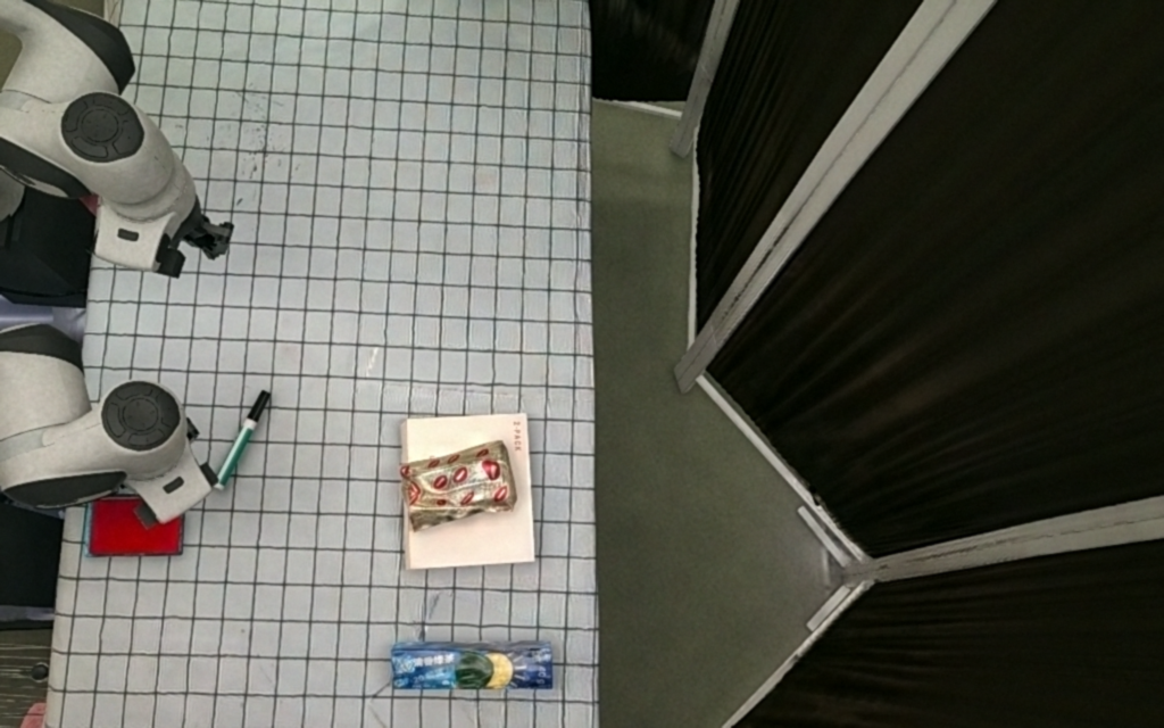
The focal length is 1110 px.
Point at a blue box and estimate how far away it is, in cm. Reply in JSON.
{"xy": [505, 664], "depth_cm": 144.8}
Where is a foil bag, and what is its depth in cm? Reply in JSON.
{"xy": [490, 466], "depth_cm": 148.1}
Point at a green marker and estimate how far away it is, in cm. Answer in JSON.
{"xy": [231, 464], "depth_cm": 151.1}
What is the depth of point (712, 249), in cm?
199.9
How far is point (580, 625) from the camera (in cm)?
151.8
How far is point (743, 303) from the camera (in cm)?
174.0
